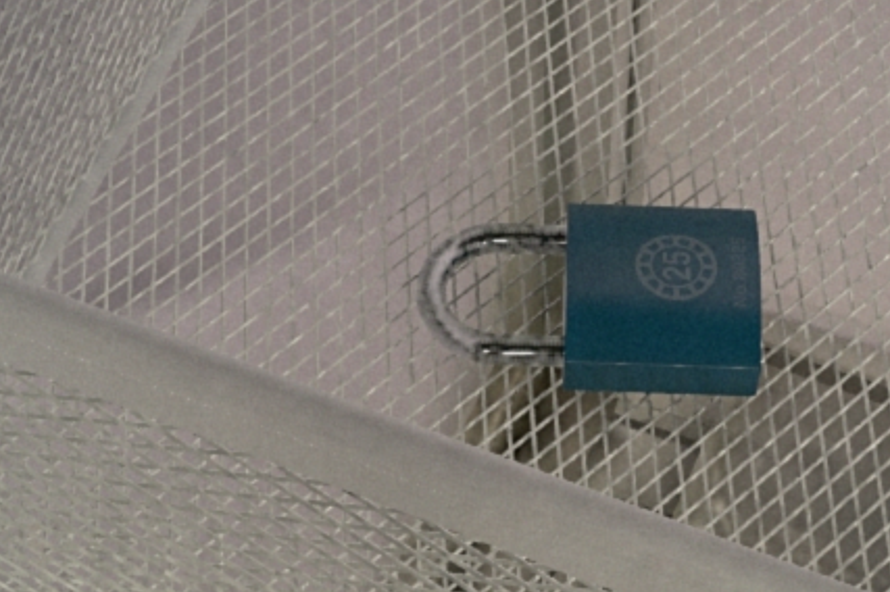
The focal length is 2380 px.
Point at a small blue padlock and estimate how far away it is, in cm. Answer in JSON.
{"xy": [622, 326], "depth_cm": 29.2}
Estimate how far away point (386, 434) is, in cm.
18.3
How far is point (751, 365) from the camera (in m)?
0.291
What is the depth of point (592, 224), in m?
0.300
